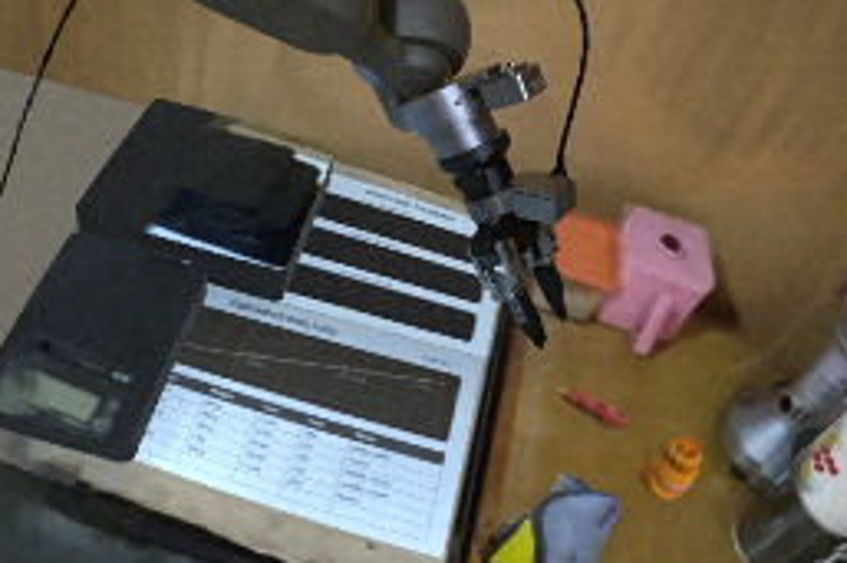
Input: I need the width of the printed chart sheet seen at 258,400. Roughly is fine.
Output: 26 cm
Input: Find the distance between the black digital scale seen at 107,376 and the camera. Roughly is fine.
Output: 57 cm
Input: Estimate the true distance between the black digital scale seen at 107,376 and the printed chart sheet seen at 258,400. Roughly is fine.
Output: 13 cm
